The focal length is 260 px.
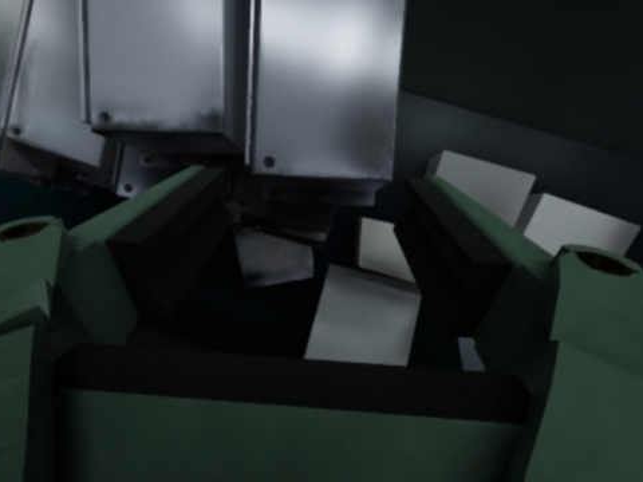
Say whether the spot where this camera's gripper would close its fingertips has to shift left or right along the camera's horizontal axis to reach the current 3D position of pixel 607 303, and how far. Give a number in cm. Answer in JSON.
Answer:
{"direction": "right", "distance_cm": 3.9}

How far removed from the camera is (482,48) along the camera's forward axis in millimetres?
251

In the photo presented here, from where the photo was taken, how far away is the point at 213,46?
0.291 ft

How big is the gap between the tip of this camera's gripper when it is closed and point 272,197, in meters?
0.029

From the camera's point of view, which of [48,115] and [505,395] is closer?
[505,395]

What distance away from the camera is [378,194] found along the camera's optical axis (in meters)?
0.250

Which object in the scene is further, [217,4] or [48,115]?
[48,115]

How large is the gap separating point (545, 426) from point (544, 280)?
1.23 inches

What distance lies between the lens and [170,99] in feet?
0.296

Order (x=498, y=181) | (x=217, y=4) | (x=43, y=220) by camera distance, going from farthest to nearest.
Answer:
1. (x=498, y=181)
2. (x=217, y=4)
3. (x=43, y=220)

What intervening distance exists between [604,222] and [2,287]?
0.339 metres

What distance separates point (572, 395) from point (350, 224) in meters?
0.231

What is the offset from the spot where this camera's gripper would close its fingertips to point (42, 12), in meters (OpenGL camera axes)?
(-0.130, 0.090, -0.013)

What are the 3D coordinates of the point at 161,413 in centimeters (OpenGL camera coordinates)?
(-1.5, -1.6, -2.4)

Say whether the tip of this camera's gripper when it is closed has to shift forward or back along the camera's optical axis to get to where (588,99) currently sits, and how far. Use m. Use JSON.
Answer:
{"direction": "forward", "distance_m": 0.153}

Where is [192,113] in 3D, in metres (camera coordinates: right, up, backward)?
(-0.047, 0.046, -0.091)

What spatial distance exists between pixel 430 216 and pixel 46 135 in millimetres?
179

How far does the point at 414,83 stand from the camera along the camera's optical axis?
0.829 ft

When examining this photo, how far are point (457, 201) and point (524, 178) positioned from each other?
20.5cm

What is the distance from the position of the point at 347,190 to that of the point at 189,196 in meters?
0.073

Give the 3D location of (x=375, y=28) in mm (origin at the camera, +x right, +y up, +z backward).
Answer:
(18, 72, -89)

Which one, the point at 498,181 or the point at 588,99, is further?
the point at 588,99

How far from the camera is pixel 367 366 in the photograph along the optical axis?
0.029 m

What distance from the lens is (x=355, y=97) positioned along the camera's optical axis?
0.091m

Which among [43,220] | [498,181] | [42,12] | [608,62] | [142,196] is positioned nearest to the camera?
[43,220]

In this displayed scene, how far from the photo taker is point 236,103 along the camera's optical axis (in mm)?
103

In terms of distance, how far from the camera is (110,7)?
8.7cm
